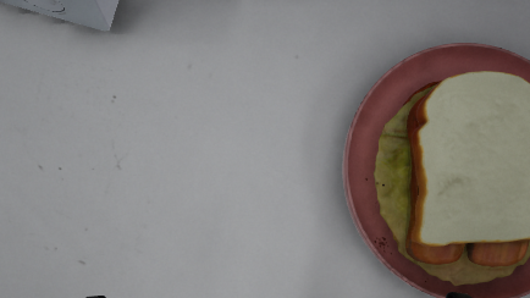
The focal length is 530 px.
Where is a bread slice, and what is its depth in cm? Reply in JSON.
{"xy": [478, 130], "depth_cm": 39.7}
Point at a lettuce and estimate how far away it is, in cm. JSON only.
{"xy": [396, 191], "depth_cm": 41.5}
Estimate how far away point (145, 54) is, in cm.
43.4
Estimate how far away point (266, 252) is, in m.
0.427
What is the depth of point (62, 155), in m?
0.419
